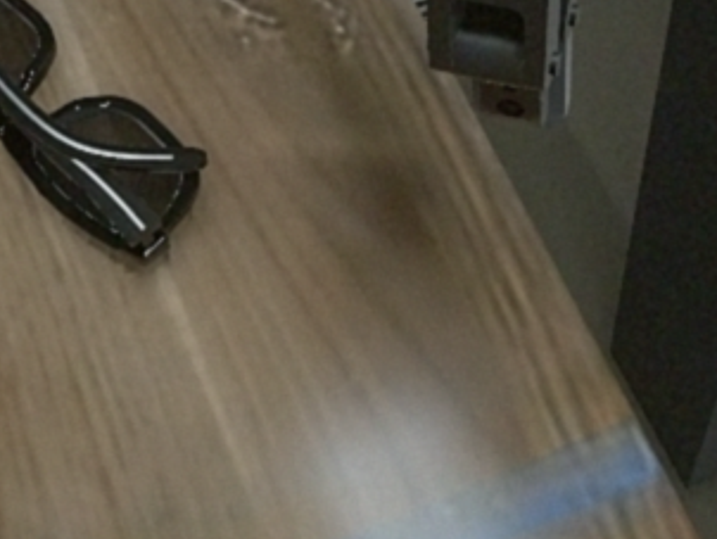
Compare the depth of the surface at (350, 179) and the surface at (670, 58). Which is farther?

The surface at (670, 58)

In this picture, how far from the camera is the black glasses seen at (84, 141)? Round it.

Approximately 0.47m

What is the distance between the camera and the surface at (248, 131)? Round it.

Approximately 0.51m

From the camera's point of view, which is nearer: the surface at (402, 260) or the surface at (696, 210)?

The surface at (402, 260)

